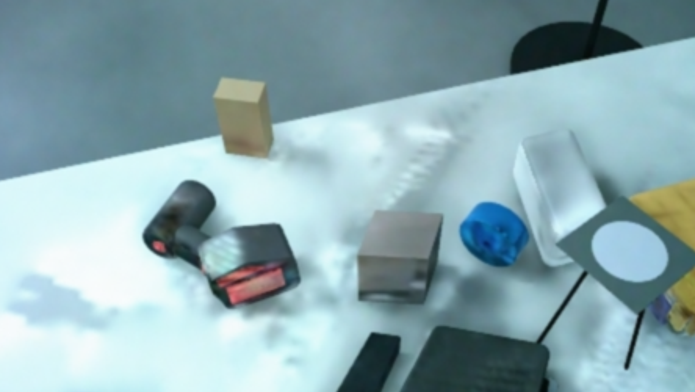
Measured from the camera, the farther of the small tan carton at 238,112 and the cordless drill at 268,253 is the small tan carton.
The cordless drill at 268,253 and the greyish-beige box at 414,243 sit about 0.170 m from each other.
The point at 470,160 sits 1.045 m from the camera.
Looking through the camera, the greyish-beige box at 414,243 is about 0.832 m away.
